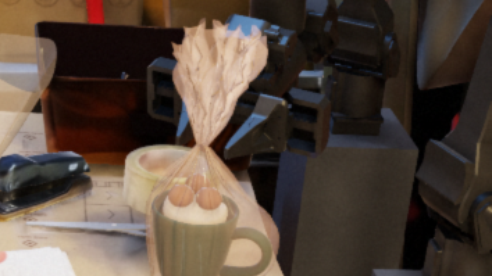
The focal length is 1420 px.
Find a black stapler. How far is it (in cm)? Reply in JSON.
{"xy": [45, 175], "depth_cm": 151.4}
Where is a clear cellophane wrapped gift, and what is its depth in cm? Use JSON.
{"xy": [203, 236], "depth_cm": 131.6}
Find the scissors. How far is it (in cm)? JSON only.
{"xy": [132, 229], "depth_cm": 148.0}
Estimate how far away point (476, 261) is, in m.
1.352
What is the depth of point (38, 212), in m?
1.513
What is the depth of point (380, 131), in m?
1.811
